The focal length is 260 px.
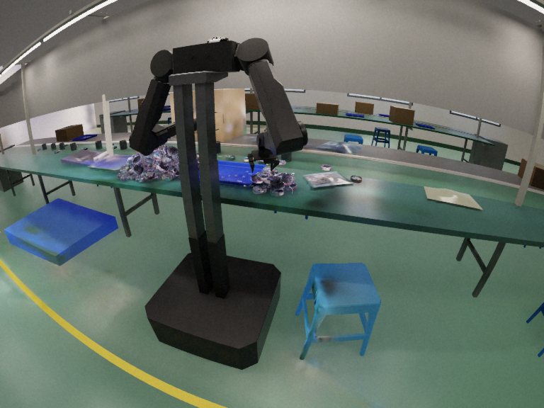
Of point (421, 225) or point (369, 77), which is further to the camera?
point (369, 77)

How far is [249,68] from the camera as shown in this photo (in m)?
0.797

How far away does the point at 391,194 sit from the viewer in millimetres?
1181

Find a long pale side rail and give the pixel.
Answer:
(486,178)

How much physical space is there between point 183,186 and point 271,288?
703 millimetres

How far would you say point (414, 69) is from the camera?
1019mm

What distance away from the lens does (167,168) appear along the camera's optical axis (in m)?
1.325

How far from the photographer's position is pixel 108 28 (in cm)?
130.2

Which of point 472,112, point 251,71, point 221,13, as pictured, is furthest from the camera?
point 221,13

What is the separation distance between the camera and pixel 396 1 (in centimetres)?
88.3

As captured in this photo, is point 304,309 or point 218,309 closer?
point 218,309

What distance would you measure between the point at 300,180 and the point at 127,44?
4.926 ft

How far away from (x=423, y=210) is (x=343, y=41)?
2.966 ft

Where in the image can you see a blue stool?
(343, 292)

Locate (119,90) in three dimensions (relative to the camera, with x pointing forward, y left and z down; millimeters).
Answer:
(1503, 1100, -820)

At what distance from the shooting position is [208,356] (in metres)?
1.080

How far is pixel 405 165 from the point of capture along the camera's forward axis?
1.607 meters

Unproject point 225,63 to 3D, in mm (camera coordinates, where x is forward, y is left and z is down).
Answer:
(824, 168, -508)

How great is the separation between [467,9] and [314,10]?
82.6 cm
